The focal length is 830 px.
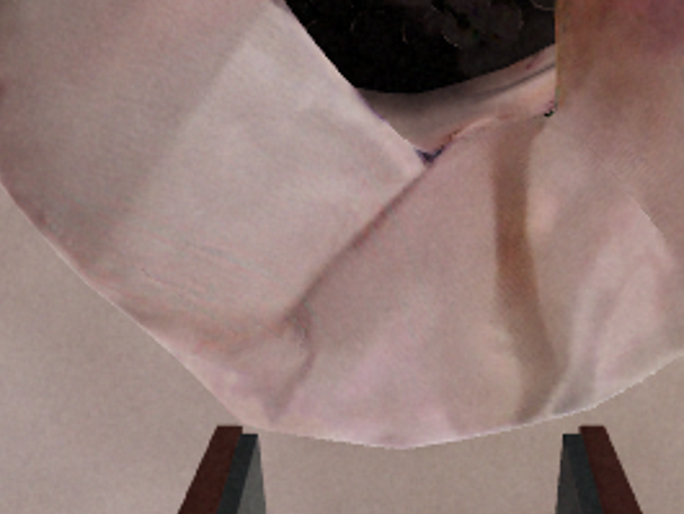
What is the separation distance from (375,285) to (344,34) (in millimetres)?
289

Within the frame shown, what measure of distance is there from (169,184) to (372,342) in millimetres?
111

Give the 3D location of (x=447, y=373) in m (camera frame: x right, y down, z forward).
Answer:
(0.046, 0.050, 0.360)

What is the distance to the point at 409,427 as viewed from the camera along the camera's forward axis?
354mm

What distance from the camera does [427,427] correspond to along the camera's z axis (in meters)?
0.354

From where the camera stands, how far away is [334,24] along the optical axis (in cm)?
60.2

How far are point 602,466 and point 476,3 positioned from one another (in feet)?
1.632

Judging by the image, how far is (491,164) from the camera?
41.0 centimetres

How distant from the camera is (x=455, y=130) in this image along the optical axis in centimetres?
44.1

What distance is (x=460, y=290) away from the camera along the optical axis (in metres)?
0.378

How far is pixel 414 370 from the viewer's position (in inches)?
14.20

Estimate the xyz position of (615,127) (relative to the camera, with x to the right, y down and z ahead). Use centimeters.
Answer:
(12.6, -6.0, 37.4)

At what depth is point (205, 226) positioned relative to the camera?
335mm

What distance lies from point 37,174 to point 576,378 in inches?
9.00

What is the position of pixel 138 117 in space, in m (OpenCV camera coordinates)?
(-0.075, -0.052, 0.314)

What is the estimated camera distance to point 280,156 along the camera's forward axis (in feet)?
1.193

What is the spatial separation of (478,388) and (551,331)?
0.042 m

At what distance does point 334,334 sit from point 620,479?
0.799ft
